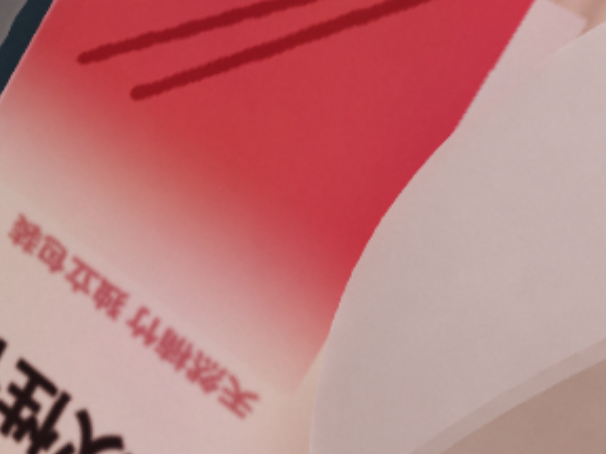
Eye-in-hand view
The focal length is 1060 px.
**For the surface at (407, 419) and the surface at (274, 238), which is farther from the camera?**
The surface at (274, 238).

**If I'm looking through this camera, how far away is the surface at (251, 408)?**
161 mm.

**Let me know whether the surface at (280, 446) is farther from the camera than 100 mm.**
Yes.

**Please give distance of the surface at (274, 238) from the surface at (45, 217).**
41 mm.

